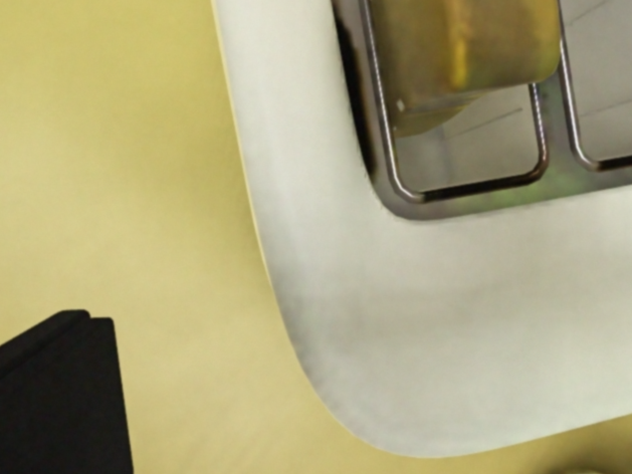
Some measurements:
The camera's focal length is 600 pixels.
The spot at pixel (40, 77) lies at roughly 27.2cm from the camera.
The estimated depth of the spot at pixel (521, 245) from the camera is 12.3cm.
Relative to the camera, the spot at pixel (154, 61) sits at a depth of 27.6cm.
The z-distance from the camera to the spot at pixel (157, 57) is 27.6cm.
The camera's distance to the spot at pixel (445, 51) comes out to 9.0cm.
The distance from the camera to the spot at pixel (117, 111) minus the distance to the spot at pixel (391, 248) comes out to 15.6cm.
